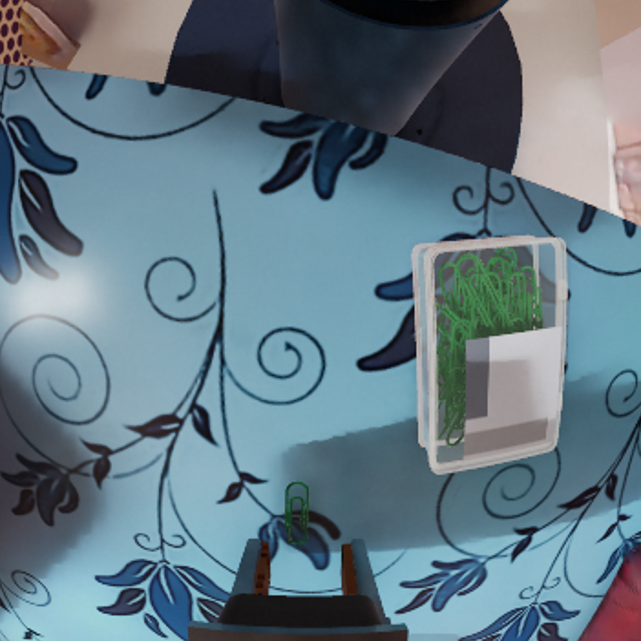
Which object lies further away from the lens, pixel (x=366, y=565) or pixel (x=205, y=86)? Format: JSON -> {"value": "pixel (x=205, y=86)"}
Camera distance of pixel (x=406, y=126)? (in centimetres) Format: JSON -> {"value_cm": 54.7}
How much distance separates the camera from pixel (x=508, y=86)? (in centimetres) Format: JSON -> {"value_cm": 54.4}
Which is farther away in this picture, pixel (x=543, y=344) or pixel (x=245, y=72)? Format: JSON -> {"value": "pixel (x=245, y=72)"}
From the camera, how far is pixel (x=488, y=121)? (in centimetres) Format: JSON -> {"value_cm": 55.6}
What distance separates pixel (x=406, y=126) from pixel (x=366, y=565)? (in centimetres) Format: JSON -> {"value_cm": 54.7}
